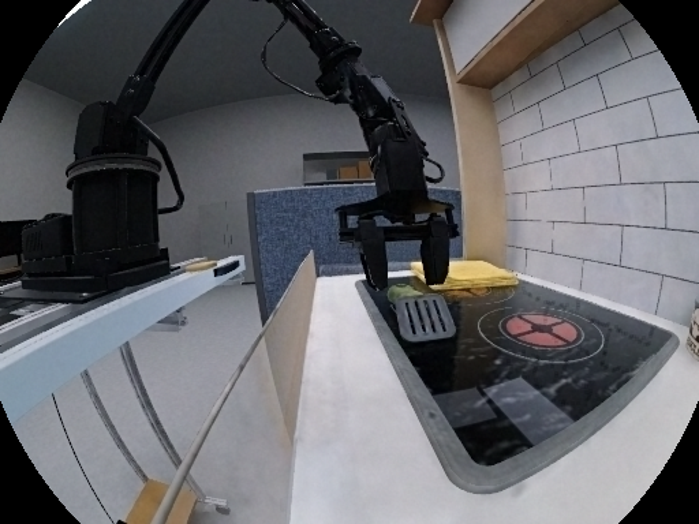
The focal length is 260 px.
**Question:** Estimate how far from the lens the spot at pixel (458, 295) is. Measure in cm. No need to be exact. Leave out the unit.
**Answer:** 22

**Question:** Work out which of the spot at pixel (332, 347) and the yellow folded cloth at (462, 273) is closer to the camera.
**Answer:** spot at pixel (332, 347)

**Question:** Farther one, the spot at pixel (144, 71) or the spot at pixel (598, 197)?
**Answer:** spot at pixel (598, 197)

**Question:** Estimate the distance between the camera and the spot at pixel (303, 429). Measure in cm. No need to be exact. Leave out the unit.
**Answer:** 8

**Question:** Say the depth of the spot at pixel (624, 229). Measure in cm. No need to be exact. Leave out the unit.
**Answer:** 14

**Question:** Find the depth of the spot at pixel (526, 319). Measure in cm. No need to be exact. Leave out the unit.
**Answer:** 15

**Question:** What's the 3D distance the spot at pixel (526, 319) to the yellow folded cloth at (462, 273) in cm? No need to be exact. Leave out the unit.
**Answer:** 12

